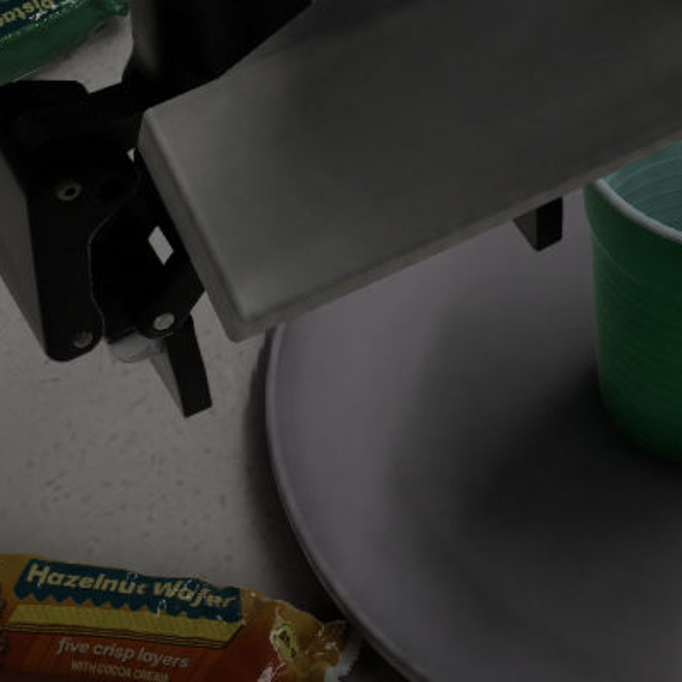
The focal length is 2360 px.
How far away does the orange candy bar seen at (69, 626) sit from the point where this was shot?
=> 65.4 cm
what is distance of the point at (645, 71) to the camera
=> 37.2 cm
Tell me how far into the scene the point at (473, 619) sits, measured from the camera.
=> 67.8 cm
For this image, determine the depth of the point at (533, 93).
=> 36.9 cm
Looking at this photo, what's the depth of the point at (86, 72)?
=> 82.6 cm
How far from the point at (45, 485) is the orange candy bar seen at (69, 626)?
=> 7.3 cm
Between the point at (16, 436) and the point at (473, 619), how far is it?
=> 15.6 cm
